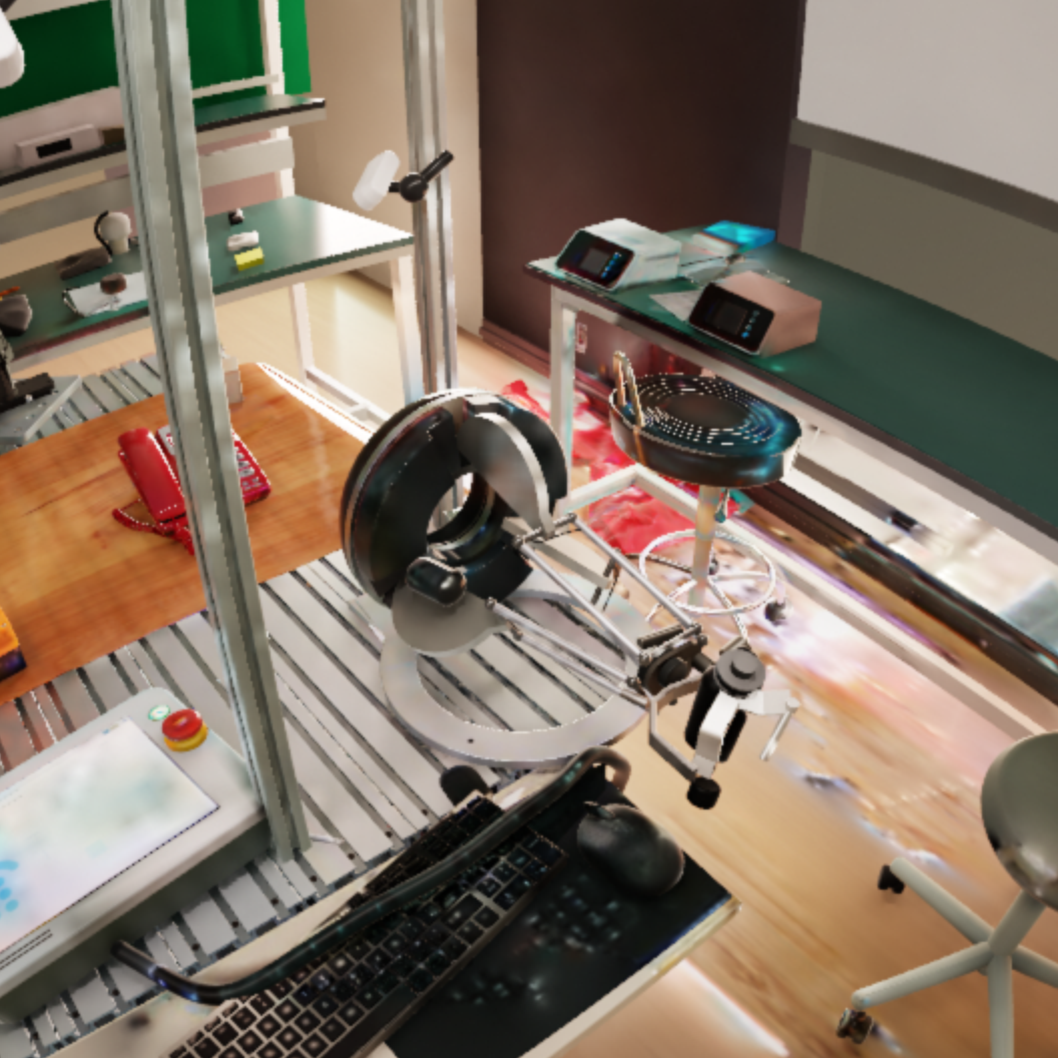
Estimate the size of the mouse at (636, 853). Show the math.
Actual span ≈ 9.7 cm
Edge pixels: (579, 824), (680, 875)
Apparent span = sqrt((680 - 579)^2 + (875 - 824)^2) = 113 px
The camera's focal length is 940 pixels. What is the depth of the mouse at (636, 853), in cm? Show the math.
Depth = focal length * actual span / apparent span = 940 * 9.7 / 113 = 80.7 cm
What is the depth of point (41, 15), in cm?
184.6
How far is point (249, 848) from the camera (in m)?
0.770
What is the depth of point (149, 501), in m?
1.138
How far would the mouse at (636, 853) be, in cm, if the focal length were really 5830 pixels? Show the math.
Depth = focal length * actual span / apparent span = 5830 * 9.7 / 113 = 500.5 cm
